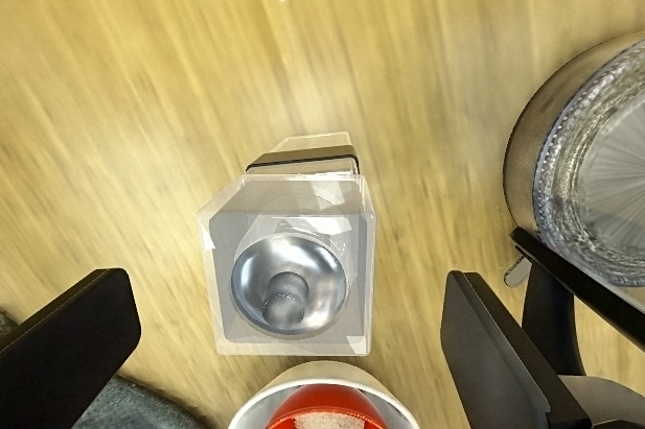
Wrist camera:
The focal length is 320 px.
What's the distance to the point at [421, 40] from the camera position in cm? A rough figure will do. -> 20
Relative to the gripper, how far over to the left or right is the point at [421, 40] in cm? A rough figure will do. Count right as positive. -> 7
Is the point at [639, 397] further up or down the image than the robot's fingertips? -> down
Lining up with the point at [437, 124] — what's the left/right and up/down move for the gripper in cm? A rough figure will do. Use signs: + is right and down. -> [8, -3]
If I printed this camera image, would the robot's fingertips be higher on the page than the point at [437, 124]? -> no
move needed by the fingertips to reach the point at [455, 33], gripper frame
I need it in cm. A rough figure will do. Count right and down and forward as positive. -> [9, -8, 15]
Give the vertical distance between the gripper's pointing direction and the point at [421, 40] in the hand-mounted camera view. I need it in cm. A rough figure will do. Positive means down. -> -8
